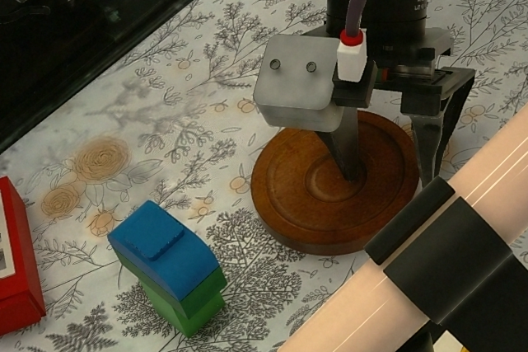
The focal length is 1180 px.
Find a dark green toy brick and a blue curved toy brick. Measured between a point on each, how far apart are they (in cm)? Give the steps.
Dark green toy brick: at (219, 279), depth ≈ 67.9 cm
Blue curved toy brick: at (159, 248), depth ≈ 65.7 cm
Difference in the image plane ≈ 3.7 cm
Depth difference = 67.9 - 65.7 = 2.2 cm
Straight-line distance = sqrt(difference in the image plane^2 + depth difference^2) = sqrt(3.7^2 + 2.2^2) = 4.3 cm
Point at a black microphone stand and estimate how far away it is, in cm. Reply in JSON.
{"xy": [469, 268], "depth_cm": 42.8}
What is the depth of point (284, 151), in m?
0.78
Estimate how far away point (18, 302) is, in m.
0.72
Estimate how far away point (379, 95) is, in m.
0.81
